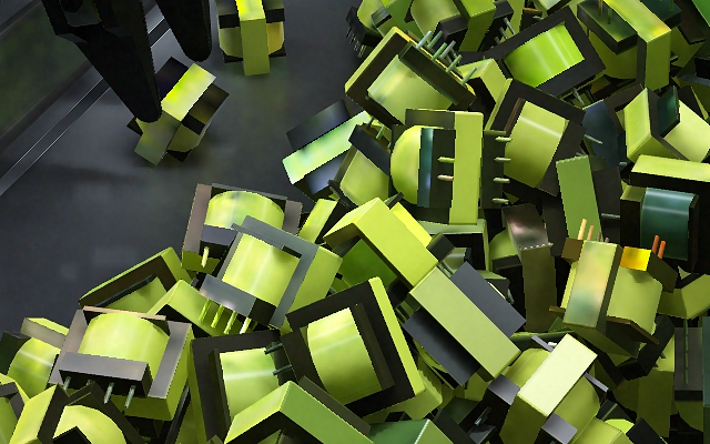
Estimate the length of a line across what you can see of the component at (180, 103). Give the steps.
Real size ≈ 3.0 cm
Edges: (146, 159), (202, 68)
Apparent size = √((202 − 146)² + (159 − 68)²) = 107 px
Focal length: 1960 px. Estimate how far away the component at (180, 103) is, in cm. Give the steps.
Distance = focal length × real size ÷ apparent size = 1960 × 3.0 ÷ 107 = 55.0 cm
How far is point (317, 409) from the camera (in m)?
0.363
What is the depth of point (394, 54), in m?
0.446
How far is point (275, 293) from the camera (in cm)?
39.4
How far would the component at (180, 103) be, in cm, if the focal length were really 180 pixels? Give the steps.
Distance = focal length × real size ÷ apparent size = 180 × 3.0 ÷ 107 = 5.0 cm
